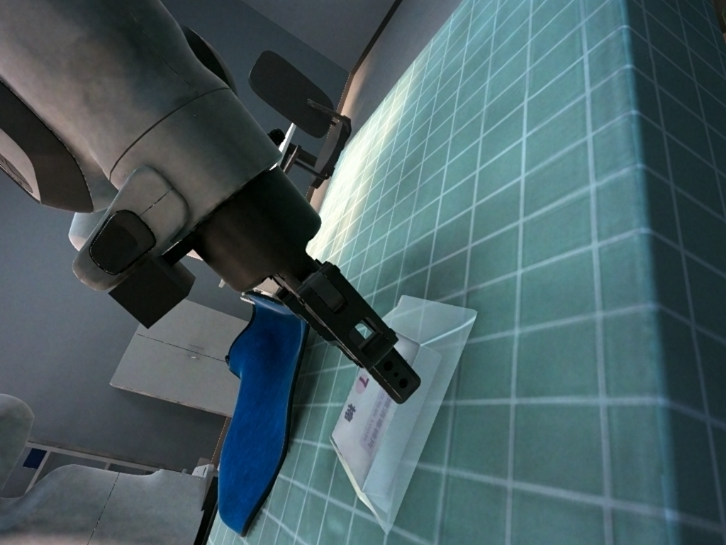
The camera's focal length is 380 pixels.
(1) How far from the white rectangular box seen at (391, 452) is the surface at (348, 311), in meters? Digits only.
Solution: 0.108
(2) What's the depth of the white rectangular box seen at (391, 452) in this frame, in meters? Digits only.
Solution: 0.246
(3) please estimate depth for the surface at (335, 312)
Report lengths in meters. Digits only.
Solution: 0.209
(4) Which one is less deep in the scene, the surface at (264, 147) or the surface at (35, 538)?
Solution: surface at (264, 147)
